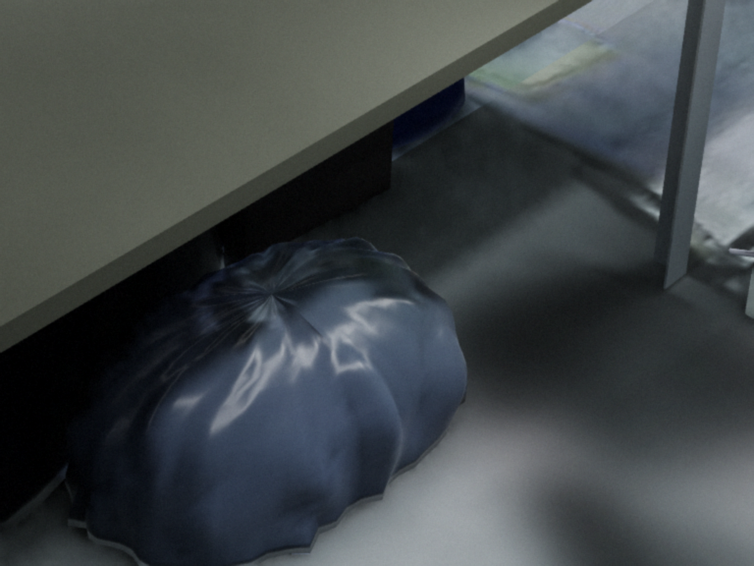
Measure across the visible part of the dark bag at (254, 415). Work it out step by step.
True size ≈ 35.2 cm
Edge pixels: (116, 548), (408, 267)
Size in the image = sqrt((408 - 116)^2 + (548 - 267)^2) = 405 px
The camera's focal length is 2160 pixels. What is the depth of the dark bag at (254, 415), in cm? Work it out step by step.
Depth = focal length * true size / size in the image = 2160 * 35.2 / 405 = 187.7 cm
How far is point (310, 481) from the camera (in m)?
1.752
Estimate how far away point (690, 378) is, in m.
1.995
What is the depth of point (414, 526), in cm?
181.4
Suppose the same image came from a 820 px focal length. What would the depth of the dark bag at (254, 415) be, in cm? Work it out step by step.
Depth = focal length * true size / size in the image = 820 * 35.2 / 405 = 71.3 cm
